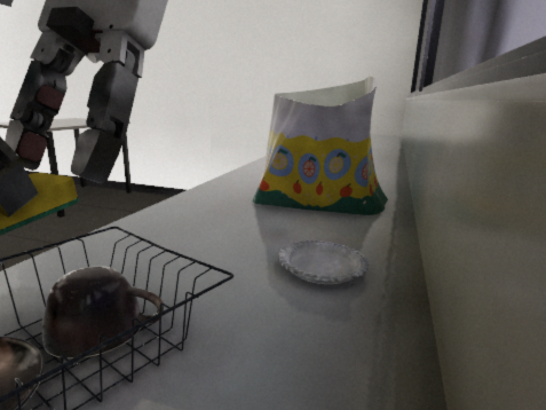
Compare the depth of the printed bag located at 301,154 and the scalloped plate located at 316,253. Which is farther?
the printed bag

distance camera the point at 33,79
43.6 cm

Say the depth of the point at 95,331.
38.5 cm

